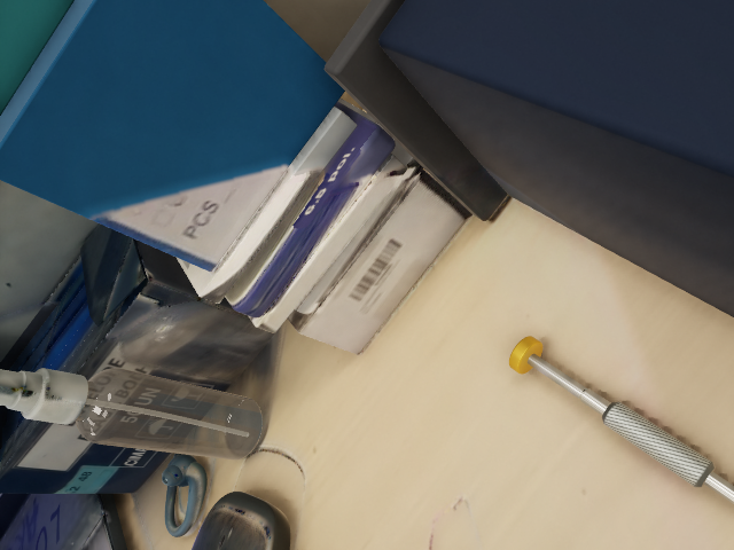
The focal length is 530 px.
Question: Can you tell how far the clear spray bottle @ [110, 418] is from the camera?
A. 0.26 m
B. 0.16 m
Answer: A. 0.26 m

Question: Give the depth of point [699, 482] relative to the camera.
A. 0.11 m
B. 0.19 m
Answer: B. 0.19 m

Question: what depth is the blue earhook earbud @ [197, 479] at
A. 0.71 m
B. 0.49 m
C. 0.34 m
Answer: C. 0.34 m

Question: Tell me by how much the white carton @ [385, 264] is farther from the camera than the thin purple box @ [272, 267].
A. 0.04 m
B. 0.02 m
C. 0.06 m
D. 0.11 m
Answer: A. 0.04 m

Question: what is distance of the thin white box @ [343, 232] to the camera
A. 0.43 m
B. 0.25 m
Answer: B. 0.25 m

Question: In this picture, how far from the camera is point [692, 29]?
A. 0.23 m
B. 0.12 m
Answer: B. 0.12 m

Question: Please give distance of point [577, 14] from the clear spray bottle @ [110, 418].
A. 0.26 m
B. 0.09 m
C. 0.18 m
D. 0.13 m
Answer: A. 0.26 m

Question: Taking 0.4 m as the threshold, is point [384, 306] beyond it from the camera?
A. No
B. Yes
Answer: A. No

